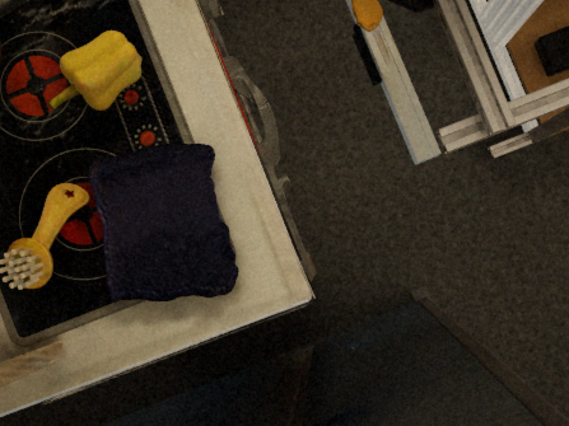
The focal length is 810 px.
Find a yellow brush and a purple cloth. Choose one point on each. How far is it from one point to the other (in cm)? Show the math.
Yellow brush: at (21, 265), depth ~ 64.3 cm
Purple cloth: at (141, 190), depth ~ 63.5 cm
Gap in the image plane ~ 11.5 cm
Depth gap = 64.3 - 63.5 = 0.8 cm
Total distance = sqrt(gap in the image plane**2 + depth gap**2) = sqrt(11.5**2 + 0.8**2) = 11.5 cm
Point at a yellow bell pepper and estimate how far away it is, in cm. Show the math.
Location: (97, 64)
Opposite edges: (69, 52), (113, 100)
Span in pixels = sqrt((113 - 69)**2 + (100 - 52)**2) = 65 px
Real span ~ 4.9 cm
Distance from the camera = focal length * real span / span in pixels = 810 * 4.9 / 65 = 61.1 cm
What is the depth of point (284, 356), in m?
1.281
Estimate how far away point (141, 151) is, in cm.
63.5
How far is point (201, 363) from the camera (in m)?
1.324
